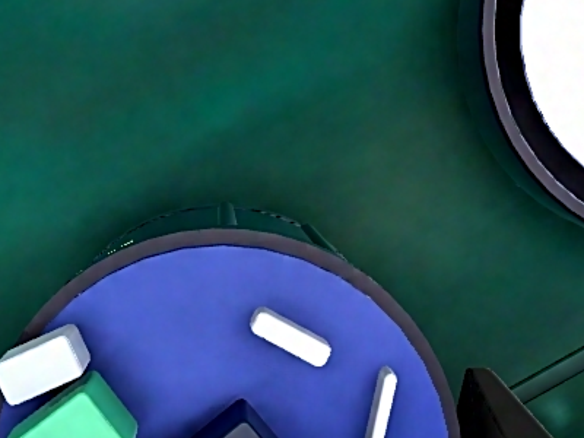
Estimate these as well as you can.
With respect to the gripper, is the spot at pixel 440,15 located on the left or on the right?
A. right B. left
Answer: A
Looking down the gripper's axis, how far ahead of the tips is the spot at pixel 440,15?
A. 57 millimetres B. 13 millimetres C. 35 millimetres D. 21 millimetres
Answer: A
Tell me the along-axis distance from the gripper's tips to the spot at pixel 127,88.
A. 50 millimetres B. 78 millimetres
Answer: A
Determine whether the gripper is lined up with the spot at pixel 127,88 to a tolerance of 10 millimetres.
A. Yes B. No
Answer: B
